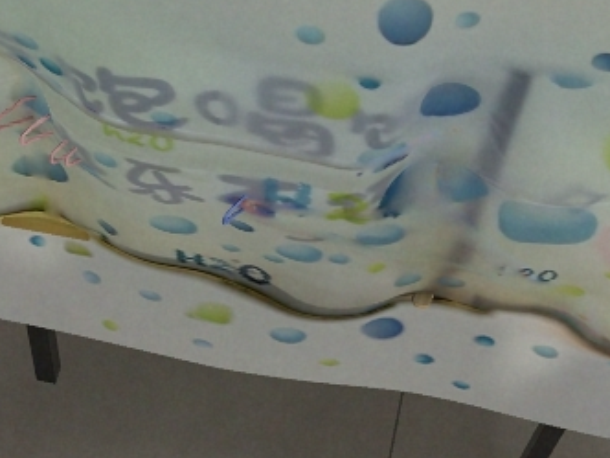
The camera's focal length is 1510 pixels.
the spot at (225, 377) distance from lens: 9 ft
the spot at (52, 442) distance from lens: 9 ft
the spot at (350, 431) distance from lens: 9 ft
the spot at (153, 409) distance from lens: 9 ft
